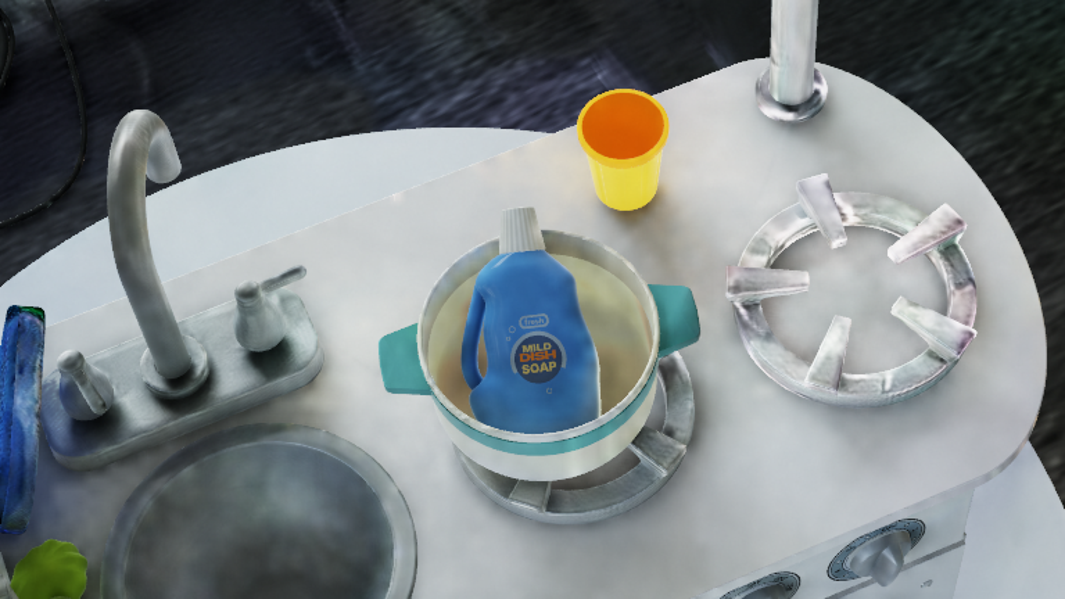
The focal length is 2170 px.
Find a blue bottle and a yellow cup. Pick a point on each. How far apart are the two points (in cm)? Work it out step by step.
Blue bottle: pixel (534, 391), depth ≈ 110.1 cm
Yellow cup: pixel (638, 125), depth ≈ 122.8 cm
Difference across the image ≈ 15.7 cm
Depth difference = 122.8 - 110.1 = 12.7 cm
Straight-line distance = sqrt(difference across the image^2 + depth difference^2) = sqrt(15.7^2 + 12.7^2) = 20.2 cm
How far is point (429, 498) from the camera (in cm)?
115.1
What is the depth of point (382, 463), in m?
1.16
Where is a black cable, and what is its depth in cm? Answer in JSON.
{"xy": [82, 158], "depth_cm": 275.9}
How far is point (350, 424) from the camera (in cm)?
117.8
